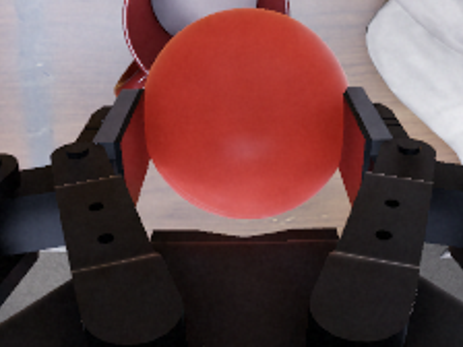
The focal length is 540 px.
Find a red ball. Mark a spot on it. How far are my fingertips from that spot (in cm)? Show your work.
Where the fingertips would meet: pixel (242, 123), depth ≈ 15.3 cm
Red ball: pixel (253, 91), depth ≈ 13.0 cm
Ahead = object depth − fingertip depth = 13.0 − 15.3 = -2.3 cm
Right of the fingertips ≈ 0.2 cm
Down from the fingertips ≈ -0.9 cm
Total distance = √(ahead² + right² + down²) = √((-2.3)² + 0.2² + (-0.9)²) = 2.5 cm
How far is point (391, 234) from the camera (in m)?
0.075
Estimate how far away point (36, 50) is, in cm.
34.9
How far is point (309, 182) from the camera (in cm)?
14.1
